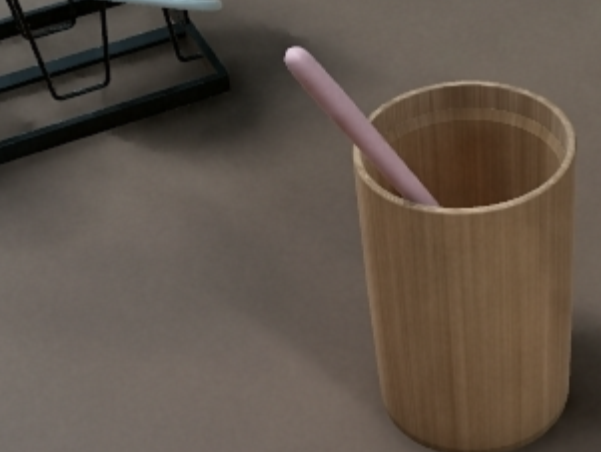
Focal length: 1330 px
Question: Need depth of the bamboo cup at pixel column 448, row 347 from the camera. (Unit: cm)
Answer: Approximately 49 centimetres.

Question: Need depth of the pink rod at pixel column 398, row 173 from the camera. (Unit: cm)
Answer: Approximately 44 centimetres.

Question: Need depth of the spot at column 494, row 353 from the camera. (Unit: cm)
Answer: Approximately 49 centimetres.

Question: Need depth of the spot at column 174, row 441 from the camera. (Unit: cm)
Answer: Approximately 56 centimetres.

Question: Need depth of the spot at column 118, row 5 from the camera. (Unit: cm)
Answer: Approximately 84 centimetres.

